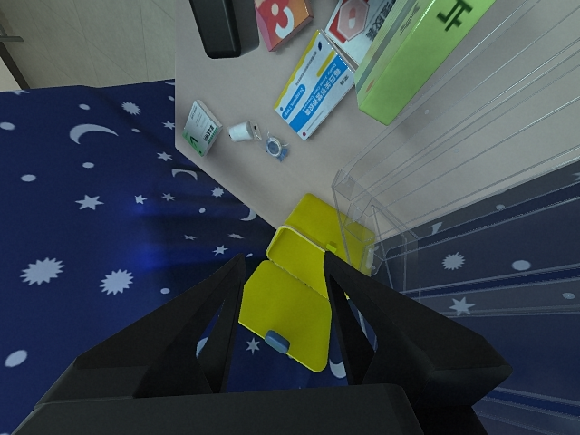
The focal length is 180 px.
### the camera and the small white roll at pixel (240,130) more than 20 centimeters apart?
yep

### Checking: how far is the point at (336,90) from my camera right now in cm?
about 26.6 centimeters

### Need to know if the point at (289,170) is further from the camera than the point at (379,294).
yep

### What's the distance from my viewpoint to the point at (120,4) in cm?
about 110.9 centimeters

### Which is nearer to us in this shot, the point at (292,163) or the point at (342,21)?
the point at (342,21)

